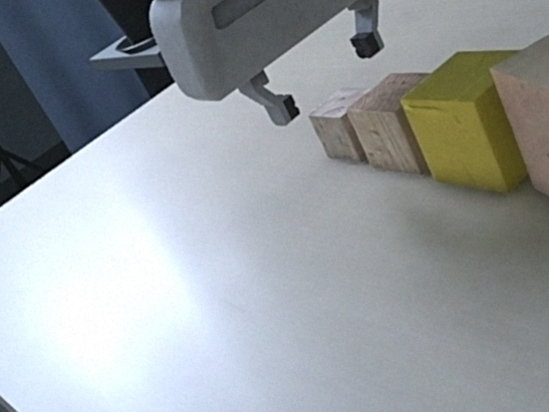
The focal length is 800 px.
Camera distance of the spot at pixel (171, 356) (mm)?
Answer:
489 mm
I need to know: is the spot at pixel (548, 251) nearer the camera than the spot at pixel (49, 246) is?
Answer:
Yes
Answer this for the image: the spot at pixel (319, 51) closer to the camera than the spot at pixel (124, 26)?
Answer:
Yes
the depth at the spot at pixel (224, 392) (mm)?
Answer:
437 mm
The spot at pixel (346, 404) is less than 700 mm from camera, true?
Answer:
Yes
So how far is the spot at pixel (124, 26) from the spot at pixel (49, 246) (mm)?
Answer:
660 mm
